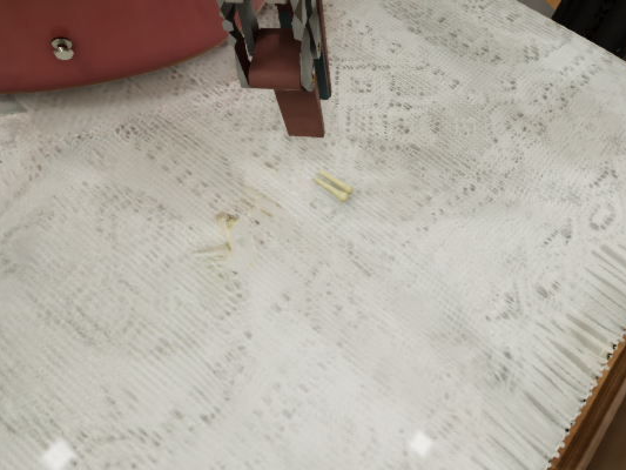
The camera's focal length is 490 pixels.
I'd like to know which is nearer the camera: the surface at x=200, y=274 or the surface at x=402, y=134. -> The surface at x=200, y=274.
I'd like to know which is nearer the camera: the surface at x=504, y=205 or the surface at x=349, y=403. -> The surface at x=349, y=403.
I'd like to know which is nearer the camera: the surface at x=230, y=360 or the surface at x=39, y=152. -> The surface at x=230, y=360.
